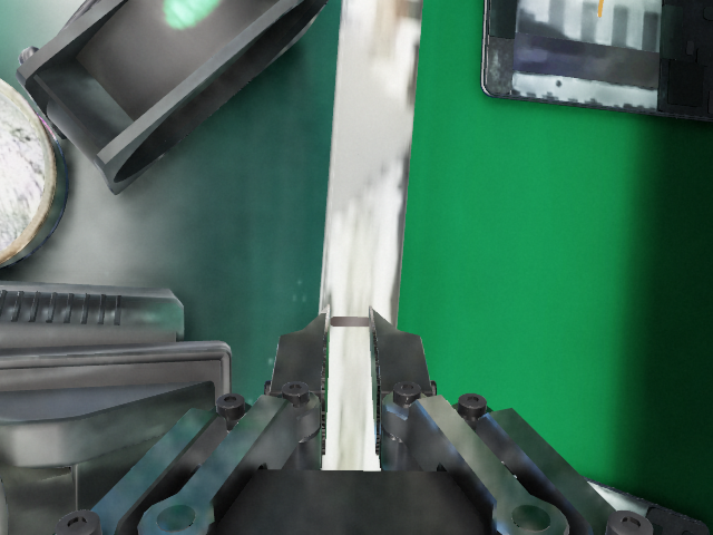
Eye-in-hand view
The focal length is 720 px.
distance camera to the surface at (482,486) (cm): 11
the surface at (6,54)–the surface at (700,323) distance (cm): 41
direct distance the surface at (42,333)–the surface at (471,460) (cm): 18
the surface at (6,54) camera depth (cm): 33
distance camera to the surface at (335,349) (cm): 37
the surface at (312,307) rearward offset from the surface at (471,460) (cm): 25
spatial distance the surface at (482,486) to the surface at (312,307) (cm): 26
